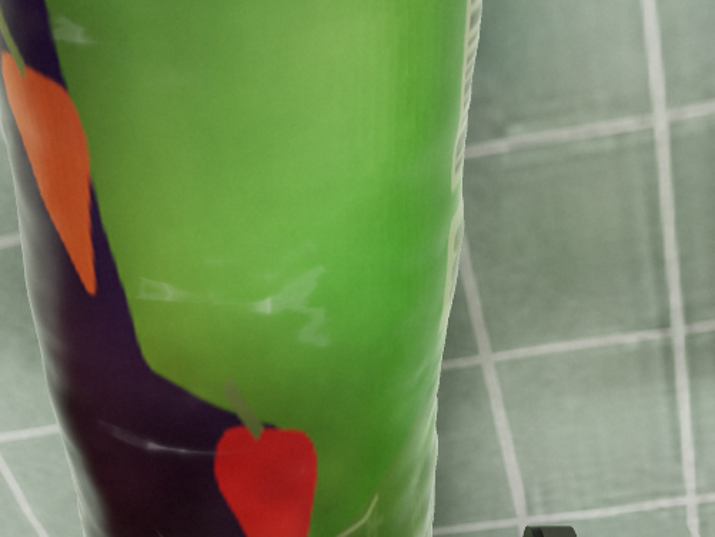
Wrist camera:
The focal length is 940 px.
Is the spot at (269,334) at less than 5 cm from the camera? Yes or no? -> No
Is the camera closer to the spot at (707,442) than to the spot at (320,40)? Yes or no? -> No
Tell me the distance from the viewpoint to the spot at (217,99). -> 10.0 cm
